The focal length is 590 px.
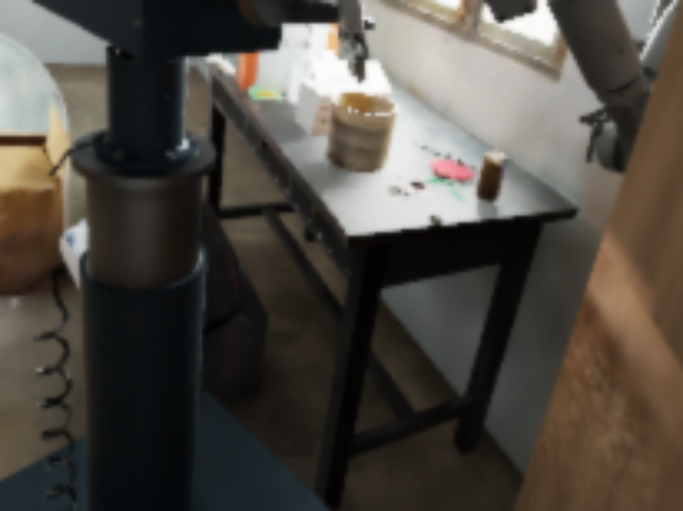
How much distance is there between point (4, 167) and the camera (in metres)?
1.84

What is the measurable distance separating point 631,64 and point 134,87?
534mm

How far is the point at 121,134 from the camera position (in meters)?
0.71

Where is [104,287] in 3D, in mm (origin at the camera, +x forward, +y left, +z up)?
(788, 279, -23)

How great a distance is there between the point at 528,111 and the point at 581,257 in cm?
38.7

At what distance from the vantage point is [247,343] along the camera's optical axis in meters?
1.67

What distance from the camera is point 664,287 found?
540 millimetres

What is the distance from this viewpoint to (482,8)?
1.53m

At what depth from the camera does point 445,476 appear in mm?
1613

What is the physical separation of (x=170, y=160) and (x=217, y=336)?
3.104 feet

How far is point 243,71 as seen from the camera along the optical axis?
155.5cm

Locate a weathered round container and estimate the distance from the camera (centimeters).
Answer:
[353, 137], 118.2 centimeters

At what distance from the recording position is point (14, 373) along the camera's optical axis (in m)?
1.78

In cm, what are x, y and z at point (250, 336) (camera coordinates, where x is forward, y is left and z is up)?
(165.9, 21.7, -18.3)

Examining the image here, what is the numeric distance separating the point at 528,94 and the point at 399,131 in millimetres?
344
